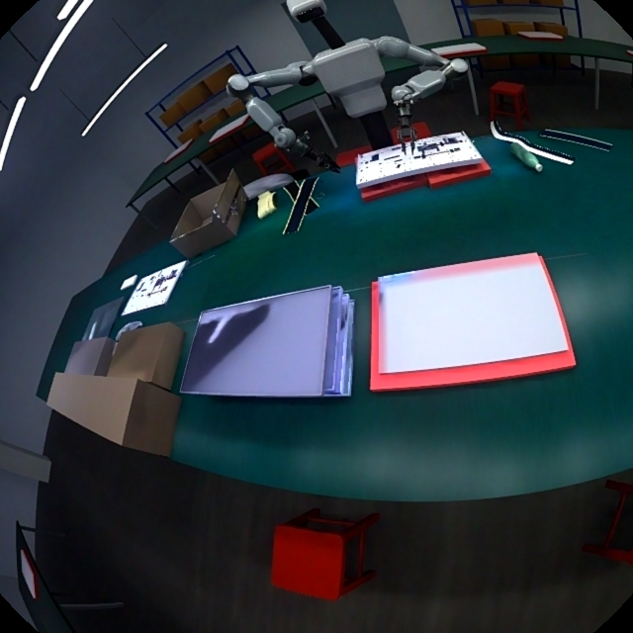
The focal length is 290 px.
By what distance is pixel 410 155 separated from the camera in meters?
1.152

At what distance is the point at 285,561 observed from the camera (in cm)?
88.6

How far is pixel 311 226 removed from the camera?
1305 millimetres

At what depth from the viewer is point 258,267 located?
4.338ft

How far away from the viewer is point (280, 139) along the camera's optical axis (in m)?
1.118

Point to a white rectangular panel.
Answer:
[472, 296]

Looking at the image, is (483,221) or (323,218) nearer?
(483,221)

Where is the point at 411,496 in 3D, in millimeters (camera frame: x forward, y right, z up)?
(614, 243, -457)

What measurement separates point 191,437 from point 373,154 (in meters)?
1.552

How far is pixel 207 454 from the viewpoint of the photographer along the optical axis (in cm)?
94.1

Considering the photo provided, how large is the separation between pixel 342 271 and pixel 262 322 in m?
0.373

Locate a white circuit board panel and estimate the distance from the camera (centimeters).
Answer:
[395,155], 120.6 centimeters

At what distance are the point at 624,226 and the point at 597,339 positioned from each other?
53.8cm

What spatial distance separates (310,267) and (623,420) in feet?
4.000

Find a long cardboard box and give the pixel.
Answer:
(110, 414)

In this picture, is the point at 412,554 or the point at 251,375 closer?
the point at 251,375

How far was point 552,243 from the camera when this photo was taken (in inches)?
29.02

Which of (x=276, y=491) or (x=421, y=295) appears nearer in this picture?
(x=421, y=295)

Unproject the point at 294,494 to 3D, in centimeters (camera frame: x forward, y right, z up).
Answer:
(145.7, -12.9, -102.6)

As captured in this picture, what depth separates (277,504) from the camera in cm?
145.9
